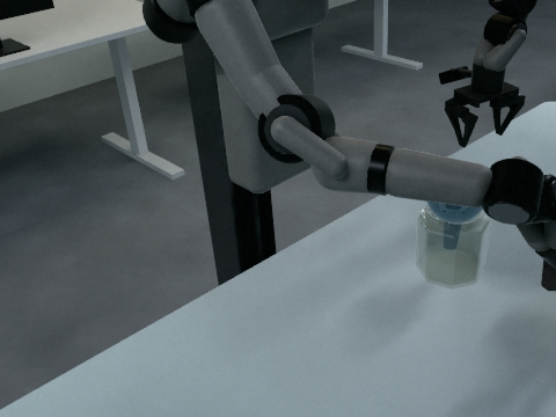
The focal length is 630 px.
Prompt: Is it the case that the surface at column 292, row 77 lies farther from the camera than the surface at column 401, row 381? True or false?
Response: true

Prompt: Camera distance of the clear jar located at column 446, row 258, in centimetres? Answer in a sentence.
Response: The distance from the camera to the clear jar located at column 446, row 258 comes out to 101.1 centimetres.

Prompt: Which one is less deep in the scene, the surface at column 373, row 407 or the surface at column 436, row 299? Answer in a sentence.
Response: Of the surface at column 373, row 407 and the surface at column 436, row 299, the camera is closer to the surface at column 373, row 407.

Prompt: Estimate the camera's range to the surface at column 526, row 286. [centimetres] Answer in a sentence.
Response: Looking through the camera, the surface at column 526, row 286 is about 103.6 centimetres away.

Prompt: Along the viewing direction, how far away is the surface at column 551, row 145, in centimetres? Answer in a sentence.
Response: Looking through the camera, the surface at column 551, row 145 is about 145.8 centimetres away.

